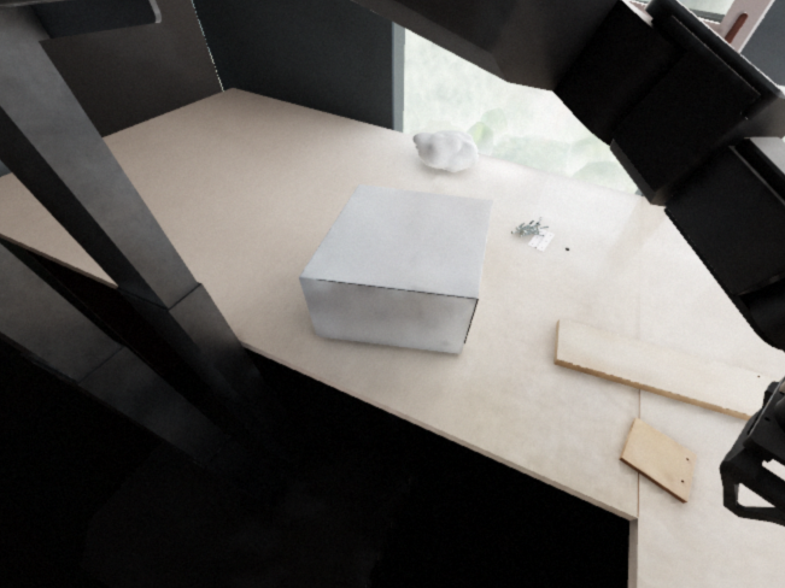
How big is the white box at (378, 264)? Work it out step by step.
Physical span ~ 21.9 cm
Endpoints: (312, 256), (480, 277)
Span in the image = sqrt((480 - 312)**2 + (277 - 256)**2) = 169 px
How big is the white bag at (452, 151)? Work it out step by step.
Physical span ~ 15.1 cm
Endpoints: (417, 151), (477, 151)
Span in the image = 477 - 417 = 60 px
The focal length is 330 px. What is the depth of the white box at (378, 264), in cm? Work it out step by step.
Depth = focal length * physical span / span in the image = 330 * 21.9 / 169 = 42.8 cm
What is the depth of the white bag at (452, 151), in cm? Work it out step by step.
Depth = focal length * physical span / span in the image = 330 * 15.1 / 60 = 83.0 cm
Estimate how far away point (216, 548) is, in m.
0.712
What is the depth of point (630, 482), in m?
0.408
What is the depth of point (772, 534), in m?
0.385
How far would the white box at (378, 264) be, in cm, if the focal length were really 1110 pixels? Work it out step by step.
Depth = focal length * physical span / span in the image = 1110 * 21.9 / 169 = 143.8 cm
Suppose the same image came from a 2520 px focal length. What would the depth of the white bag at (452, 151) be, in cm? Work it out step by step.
Depth = focal length * physical span / span in the image = 2520 * 15.1 / 60 = 634.2 cm
